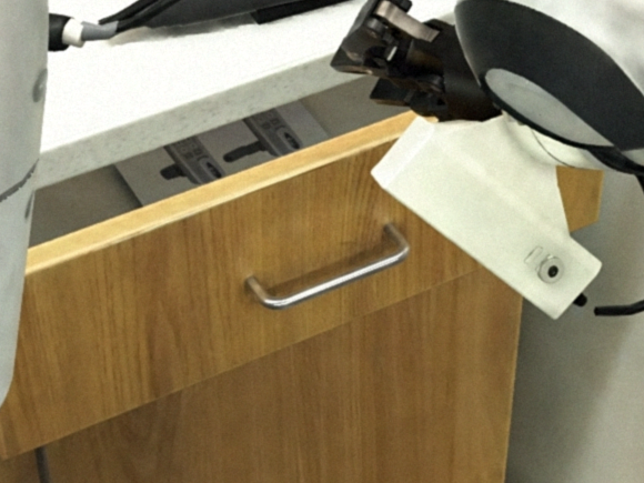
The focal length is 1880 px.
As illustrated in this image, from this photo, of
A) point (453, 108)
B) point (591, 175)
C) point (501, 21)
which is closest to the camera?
point (501, 21)

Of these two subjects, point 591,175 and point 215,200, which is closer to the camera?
point 215,200

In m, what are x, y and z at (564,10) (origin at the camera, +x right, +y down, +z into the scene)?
(0.100, -0.096, 0.774)

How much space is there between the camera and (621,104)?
0.80m

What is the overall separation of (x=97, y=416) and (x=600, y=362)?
1.739 ft

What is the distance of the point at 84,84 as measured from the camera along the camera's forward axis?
115.2 cm

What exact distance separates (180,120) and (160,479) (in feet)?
1.16

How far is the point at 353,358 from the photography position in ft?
4.67

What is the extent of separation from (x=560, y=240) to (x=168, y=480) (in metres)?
0.54

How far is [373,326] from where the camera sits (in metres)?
1.41

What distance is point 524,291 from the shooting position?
3.147 ft

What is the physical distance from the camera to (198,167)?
133.2cm

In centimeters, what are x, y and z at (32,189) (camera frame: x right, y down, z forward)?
(-7.2, -1.3, 47.2)

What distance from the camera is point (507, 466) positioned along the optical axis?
1.82 m

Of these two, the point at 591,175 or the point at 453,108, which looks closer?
the point at 453,108

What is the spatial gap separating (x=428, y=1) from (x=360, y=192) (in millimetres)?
134

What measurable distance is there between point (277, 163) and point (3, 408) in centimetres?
22.3

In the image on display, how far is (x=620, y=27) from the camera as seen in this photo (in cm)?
77.7

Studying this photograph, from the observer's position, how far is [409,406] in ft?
4.92

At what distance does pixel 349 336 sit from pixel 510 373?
0.20 meters

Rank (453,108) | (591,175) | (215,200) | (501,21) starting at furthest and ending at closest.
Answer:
(591,175)
(215,200)
(453,108)
(501,21)

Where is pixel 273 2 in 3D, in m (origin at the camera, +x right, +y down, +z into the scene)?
(-0.030, -0.150, 1.184)
